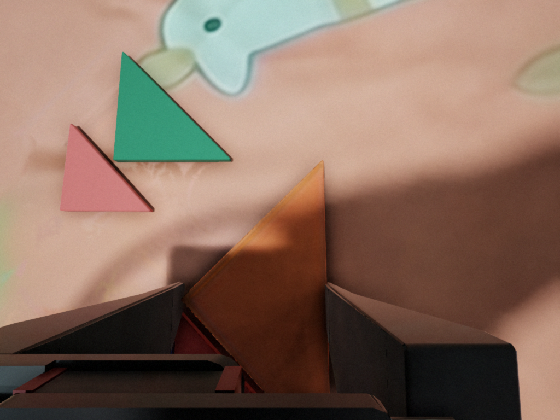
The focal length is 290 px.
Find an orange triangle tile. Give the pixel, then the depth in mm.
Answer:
[251, 324], 124 mm

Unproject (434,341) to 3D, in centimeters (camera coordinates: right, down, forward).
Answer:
(2.9, 2.4, 5.4)

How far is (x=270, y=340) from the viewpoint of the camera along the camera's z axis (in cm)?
12.2

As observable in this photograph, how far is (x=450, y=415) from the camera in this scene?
5.2 cm

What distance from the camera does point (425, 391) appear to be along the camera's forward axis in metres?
0.052

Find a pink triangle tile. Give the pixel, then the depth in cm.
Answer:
(91, 181), 14.4 cm

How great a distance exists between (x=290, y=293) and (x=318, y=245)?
0.94 inches

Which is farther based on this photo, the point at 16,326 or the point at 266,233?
the point at 266,233

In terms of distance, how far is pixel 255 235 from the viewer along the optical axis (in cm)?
13.0

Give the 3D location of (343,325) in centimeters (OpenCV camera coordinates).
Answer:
(2.0, 3.7, 9.4)

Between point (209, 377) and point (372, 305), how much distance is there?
0.053 metres

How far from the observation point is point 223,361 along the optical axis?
4.9cm

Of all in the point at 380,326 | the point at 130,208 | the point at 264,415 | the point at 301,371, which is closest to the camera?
the point at 264,415

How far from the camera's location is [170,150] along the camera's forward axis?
0.475ft

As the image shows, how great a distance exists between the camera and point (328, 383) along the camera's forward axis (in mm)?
119

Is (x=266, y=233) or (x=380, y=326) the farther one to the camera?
(x=266, y=233)

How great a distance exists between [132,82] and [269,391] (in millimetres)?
159

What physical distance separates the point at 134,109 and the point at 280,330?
12.7 cm

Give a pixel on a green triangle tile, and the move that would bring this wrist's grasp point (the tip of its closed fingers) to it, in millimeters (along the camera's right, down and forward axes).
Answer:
[141, 129], offset (-58, -86, 17)

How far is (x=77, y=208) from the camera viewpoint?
0.142 meters
